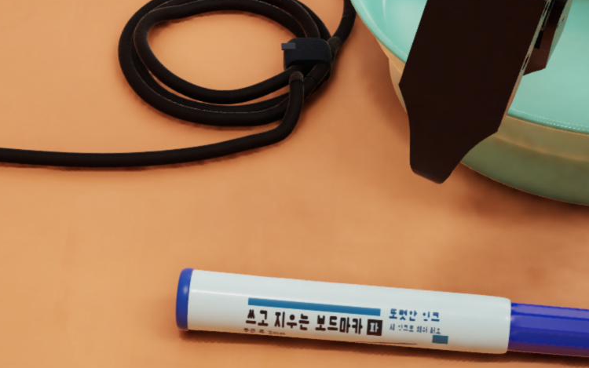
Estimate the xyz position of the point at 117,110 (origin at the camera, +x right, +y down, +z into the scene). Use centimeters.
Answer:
(-6.1, -2.5, 65.7)

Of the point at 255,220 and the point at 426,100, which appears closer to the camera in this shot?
the point at 426,100

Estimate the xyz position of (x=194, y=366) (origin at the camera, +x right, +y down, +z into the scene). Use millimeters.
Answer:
(-29, 54, 565)

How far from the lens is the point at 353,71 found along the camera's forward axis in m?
0.675

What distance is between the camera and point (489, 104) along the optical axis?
515mm

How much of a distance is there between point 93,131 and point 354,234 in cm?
10.0

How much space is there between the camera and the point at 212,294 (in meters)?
0.564

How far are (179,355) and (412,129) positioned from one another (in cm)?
10.2

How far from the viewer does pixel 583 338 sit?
0.560m

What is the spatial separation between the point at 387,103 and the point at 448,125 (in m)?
0.140

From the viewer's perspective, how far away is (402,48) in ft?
2.107

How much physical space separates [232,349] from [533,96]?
13.4cm

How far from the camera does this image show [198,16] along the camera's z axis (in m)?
0.699

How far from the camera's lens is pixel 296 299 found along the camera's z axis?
56.3 cm

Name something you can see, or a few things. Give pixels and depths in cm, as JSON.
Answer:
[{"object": "blue-capped white marker", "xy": [488, 318], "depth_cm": 56.0}]

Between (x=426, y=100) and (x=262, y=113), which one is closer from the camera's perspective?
(x=426, y=100)

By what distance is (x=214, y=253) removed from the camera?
23.73 inches

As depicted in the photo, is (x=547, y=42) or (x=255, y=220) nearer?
(x=547, y=42)
